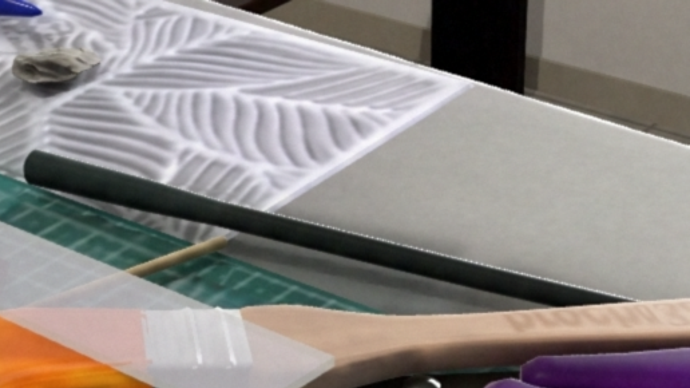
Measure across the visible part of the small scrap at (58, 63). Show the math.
Physical size ≈ 2.4 cm
Edges: (12, 69), (99, 59)
Size in pixels = √((99 − 12)² + (69 − 59)²) = 88 px
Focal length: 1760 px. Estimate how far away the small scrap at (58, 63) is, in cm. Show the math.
Depth = focal length × physical size ÷ size in pixels = 1760 × 2.4 ÷ 88 = 48.0 cm
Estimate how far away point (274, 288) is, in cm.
37.1
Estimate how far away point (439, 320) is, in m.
0.335
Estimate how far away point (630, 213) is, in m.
0.399
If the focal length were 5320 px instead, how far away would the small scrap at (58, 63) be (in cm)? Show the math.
Depth = focal length × physical size ÷ size in pixels = 5320 × 2.4 ÷ 88 = 145.1 cm
